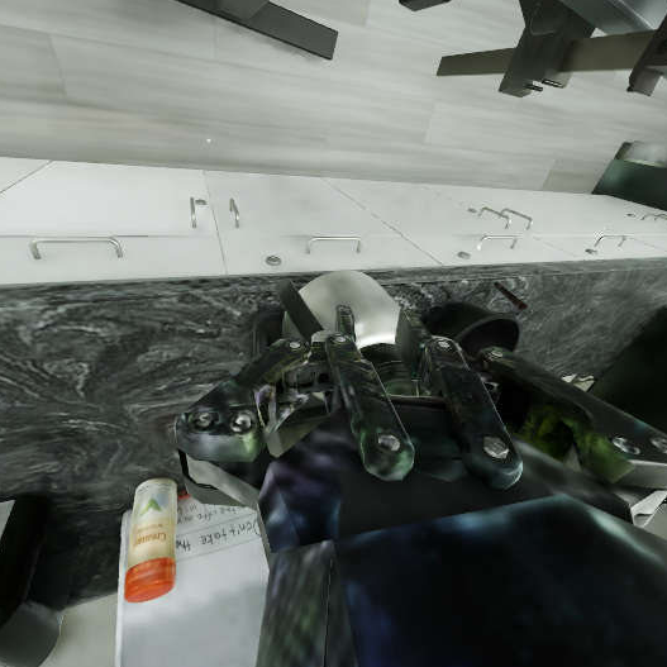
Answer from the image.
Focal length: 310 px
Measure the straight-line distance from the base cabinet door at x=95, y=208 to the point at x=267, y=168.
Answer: 689 millimetres
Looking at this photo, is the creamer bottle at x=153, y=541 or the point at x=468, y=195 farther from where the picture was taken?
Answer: the point at x=468, y=195
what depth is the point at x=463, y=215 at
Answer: 929 millimetres
